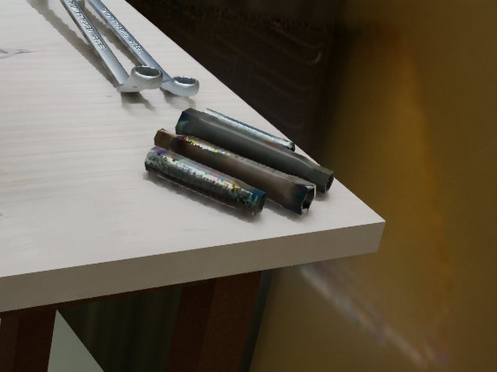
Judging by the image, how wide do you think the short tube spanner at x=205, y=174 is? Answer in a sentence.

The short tube spanner at x=205, y=174 has a width of 1.9 cm.

Compute the norm of the vector from the silver ring wrench at x=139, y=78 to the short tube spanner at x=205, y=174. Answer in a sentence.

Taking depth into account, the silver ring wrench at x=139, y=78 and the short tube spanner at x=205, y=174 are 13.4 cm apart.

Depth to the silver ring wrench at x=139, y=78, please. Answer in a sentence.

Measured from the camera, the silver ring wrench at x=139, y=78 is 94.0 cm away.

